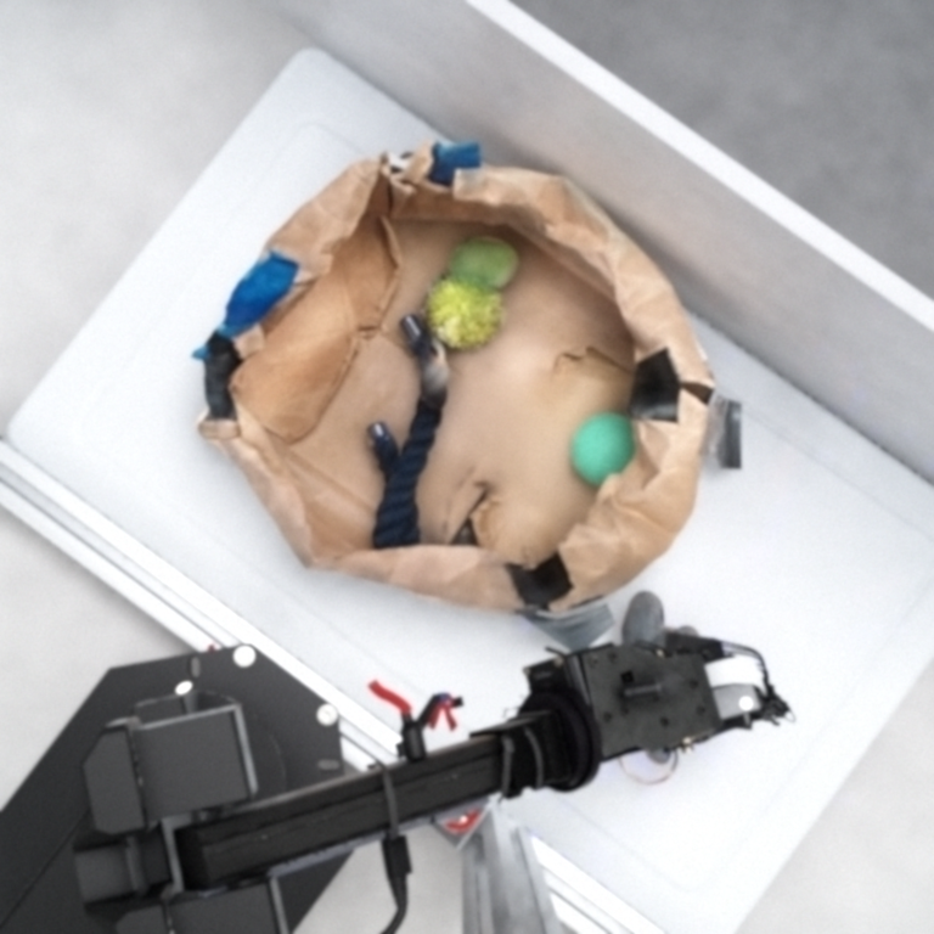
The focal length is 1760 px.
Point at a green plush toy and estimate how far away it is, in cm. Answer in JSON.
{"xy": [457, 308], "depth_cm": 102.8}
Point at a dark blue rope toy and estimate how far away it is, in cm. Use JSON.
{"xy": [399, 519], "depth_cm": 104.4}
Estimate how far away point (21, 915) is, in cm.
97.5
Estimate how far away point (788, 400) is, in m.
1.070
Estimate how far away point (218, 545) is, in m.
1.062
